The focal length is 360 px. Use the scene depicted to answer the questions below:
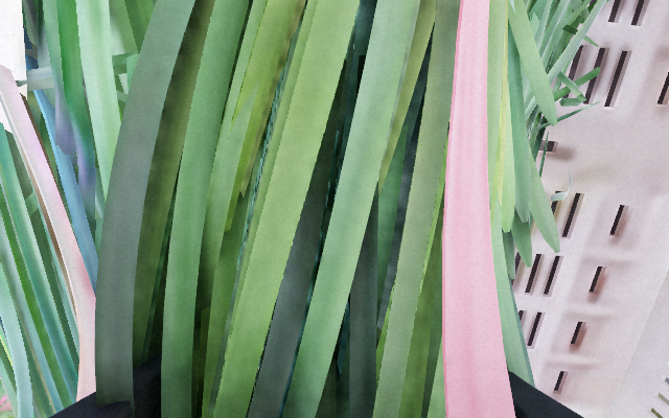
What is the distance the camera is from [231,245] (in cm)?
8.1

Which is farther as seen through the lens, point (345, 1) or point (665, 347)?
point (665, 347)

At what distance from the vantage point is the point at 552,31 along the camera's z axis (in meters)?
0.11

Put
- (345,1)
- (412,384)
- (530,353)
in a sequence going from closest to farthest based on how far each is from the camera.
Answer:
(345,1) → (412,384) → (530,353)

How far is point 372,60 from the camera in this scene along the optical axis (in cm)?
5.6

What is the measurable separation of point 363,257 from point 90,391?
8.3 cm

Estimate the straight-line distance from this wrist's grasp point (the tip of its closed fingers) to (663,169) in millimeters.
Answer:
205

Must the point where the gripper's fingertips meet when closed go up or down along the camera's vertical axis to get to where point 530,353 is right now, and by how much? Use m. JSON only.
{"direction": "down", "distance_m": 0.050}

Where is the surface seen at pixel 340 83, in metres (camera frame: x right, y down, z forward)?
(0.001, -0.025, 0.071)

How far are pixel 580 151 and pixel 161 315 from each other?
0.21m

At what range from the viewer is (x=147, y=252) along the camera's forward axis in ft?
0.25

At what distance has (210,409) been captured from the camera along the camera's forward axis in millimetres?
82

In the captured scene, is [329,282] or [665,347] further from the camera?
[665,347]

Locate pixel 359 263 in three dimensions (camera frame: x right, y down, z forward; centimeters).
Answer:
(0.5, 1.0, 6.7)

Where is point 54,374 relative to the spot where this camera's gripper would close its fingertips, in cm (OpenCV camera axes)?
(-9.0, 1.4, 0.5)

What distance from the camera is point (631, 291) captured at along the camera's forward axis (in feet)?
0.71

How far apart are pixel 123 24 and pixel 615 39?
0.21 m

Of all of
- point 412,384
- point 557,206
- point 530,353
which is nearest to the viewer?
point 412,384

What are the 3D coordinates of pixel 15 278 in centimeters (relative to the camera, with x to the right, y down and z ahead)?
(-9.3, 2.0, 10.6)

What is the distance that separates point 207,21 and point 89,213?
0.192 feet

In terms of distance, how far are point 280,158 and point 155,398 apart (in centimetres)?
6.2

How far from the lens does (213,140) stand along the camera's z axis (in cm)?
7.2

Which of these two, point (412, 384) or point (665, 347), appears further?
point (665, 347)

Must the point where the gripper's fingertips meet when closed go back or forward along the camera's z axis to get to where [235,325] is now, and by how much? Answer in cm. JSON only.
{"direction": "back", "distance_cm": 5.3}

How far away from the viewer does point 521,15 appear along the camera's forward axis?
0.08 meters

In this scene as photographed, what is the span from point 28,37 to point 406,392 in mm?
121

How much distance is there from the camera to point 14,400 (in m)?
0.13
